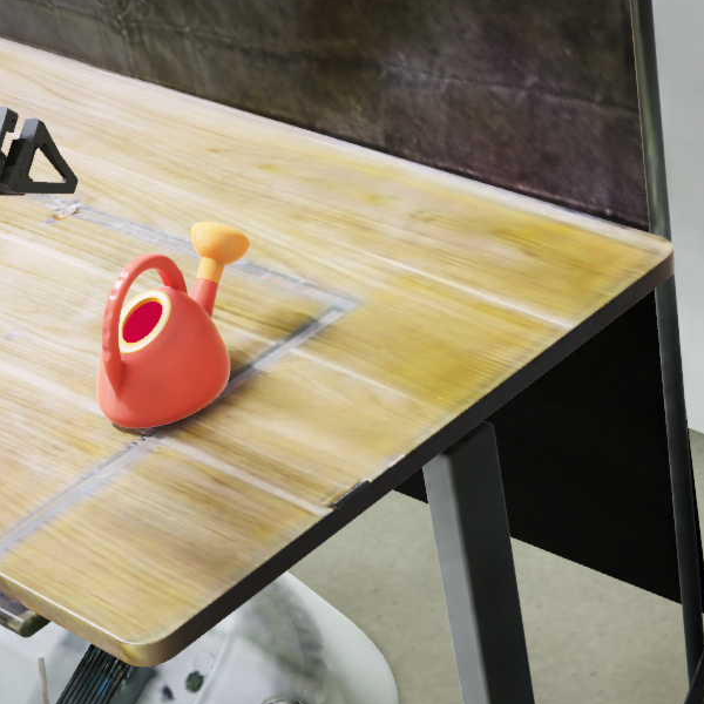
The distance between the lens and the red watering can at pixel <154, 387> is 2.13 m.
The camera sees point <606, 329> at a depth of 2.47 m.
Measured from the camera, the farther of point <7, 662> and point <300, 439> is point <7, 662>.
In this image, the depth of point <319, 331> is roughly 2.25 m.
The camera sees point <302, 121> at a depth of 2.65 m.
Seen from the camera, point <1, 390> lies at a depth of 2.25 m.
